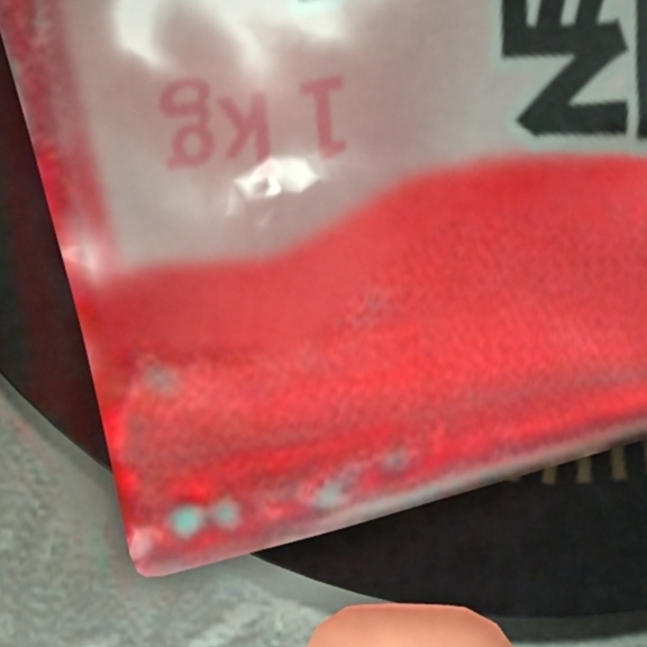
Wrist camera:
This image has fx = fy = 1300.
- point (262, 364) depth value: 22.4 cm
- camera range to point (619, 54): 21.2 cm
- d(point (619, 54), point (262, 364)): 7.9 cm
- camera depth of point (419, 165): 21.2 cm
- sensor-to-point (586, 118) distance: 21.5 cm
